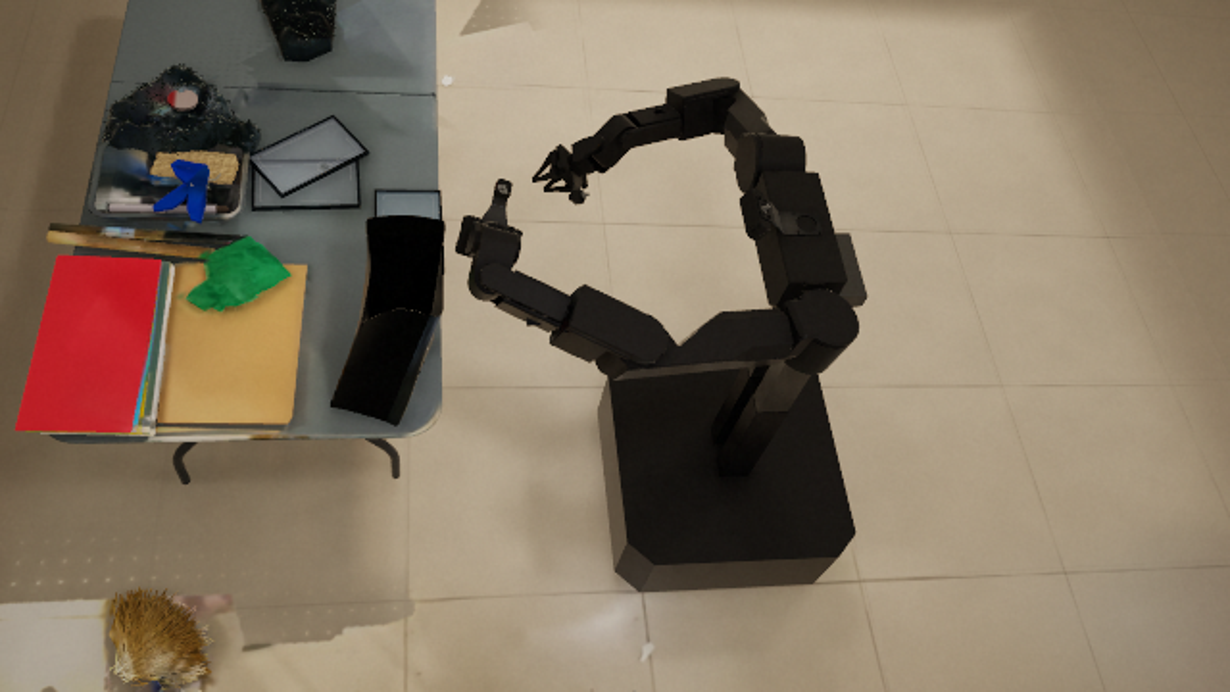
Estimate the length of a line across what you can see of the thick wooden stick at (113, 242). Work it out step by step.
Real span: about 33.0 cm
Edges: (46, 236), (211, 253)
Apparent span = sqrt((211 - 46)^2 + (253 - 236)^2) = 166 px
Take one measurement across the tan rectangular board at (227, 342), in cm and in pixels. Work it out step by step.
Real span: about 26.2 cm
Edges: (167, 337), (299, 350)
Apparent span = sqrt((299 - 167)^2 + (350 - 337)^2) = 133 px
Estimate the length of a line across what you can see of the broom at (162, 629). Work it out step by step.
Real span: about 23.3 cm
Edges: (160, 684), (164, 590)
Apparent span = sqrt((164 - 160)^2 + (684 - 590)^2) = 94 px
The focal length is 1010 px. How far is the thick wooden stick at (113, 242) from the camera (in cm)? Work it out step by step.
Distance from the camera = focal length * real span / apparent span = 1010 * 33.0 / 166 = 200.8 cm
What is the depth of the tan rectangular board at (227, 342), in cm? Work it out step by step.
Distance from the camera = focal length * real span / apparent span = 1010 * 26.2 / 133 = 199.0 cm
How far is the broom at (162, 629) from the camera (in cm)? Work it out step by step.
Distance from the camera = focal length * real span / apparent span = 1010 * 23.3 / 94 = 250.4 cm
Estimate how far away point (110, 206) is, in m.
2.150
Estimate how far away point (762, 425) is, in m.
2.415
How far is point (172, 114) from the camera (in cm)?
228.0
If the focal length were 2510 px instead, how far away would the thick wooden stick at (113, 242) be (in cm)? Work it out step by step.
Distance from the camera = focal length * real span / apparent span = 2510 * 33.0 / 166 = 499.0 cm
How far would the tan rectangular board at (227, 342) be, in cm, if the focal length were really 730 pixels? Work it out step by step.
Distance from the camera = focal length * real span / apparent span = 730 * 26.2 / 133 = 143.8 cm
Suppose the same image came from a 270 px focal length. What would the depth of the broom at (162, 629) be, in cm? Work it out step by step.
Distance from the camera = focal length * real span / apparent span = 270 * 23.3 / 94 = 66.9 cm
